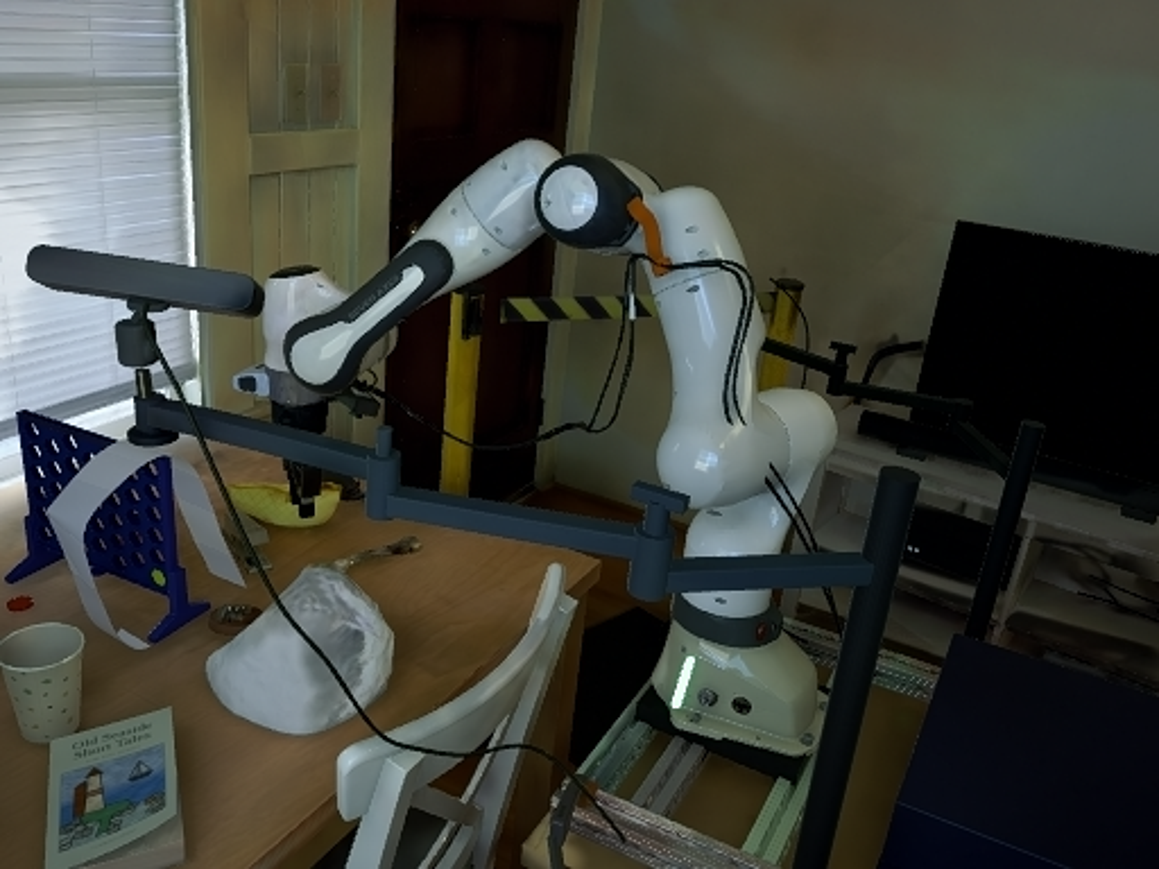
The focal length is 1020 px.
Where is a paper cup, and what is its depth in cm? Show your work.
Pixel: (37, 655)
Edge pixels: (43, 624), (43, 741)
Size in the image = 741 - 624 = 117 px
True size: about 12.9 cm
Distance = focal length * true size / size in the image = 1020 * 12.9 / 117 = 112.5 cm
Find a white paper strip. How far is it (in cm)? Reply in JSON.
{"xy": [195, 503], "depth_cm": 139.2}
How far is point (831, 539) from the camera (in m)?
2.69
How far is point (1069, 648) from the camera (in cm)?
231.7
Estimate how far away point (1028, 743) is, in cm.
111.4
